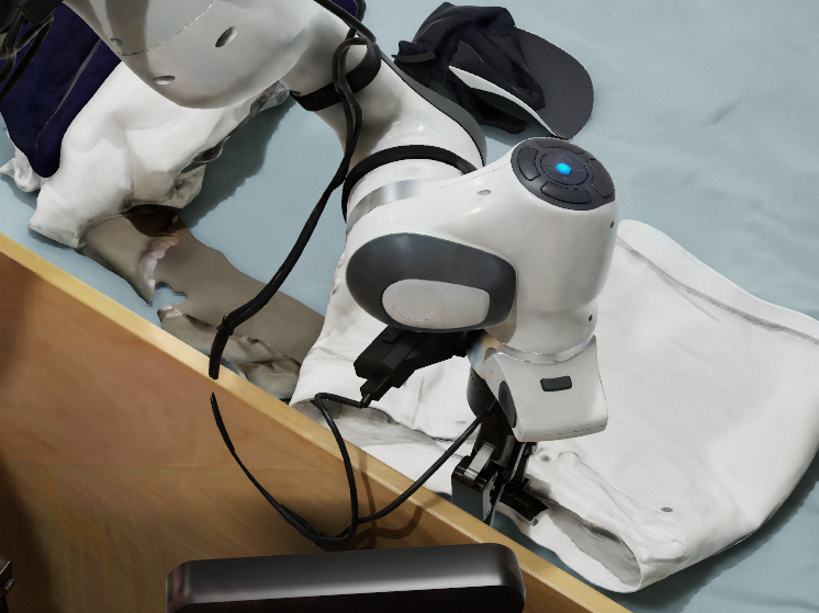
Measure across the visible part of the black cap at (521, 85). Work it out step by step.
True size ≈ 20.8 cm
Endpoints: (425, 20), (582, 127)
Size in the image = sqrt((582 - 425)^2 + (127 - 20)^2) = 190 px
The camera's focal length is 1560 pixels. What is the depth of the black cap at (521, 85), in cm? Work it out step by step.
Distance from the camera = focal length * true size / size in the image = 1560 * 20.8 / 190 = 170.8 cm
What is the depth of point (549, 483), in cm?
127.6
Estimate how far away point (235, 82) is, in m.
0.91
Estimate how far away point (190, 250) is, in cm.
150.3
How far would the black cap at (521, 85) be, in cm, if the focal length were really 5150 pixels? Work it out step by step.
Distance from the camera = focal length * true size / size in the image = 5150 * 20.8 / 190 = 563.8 cm
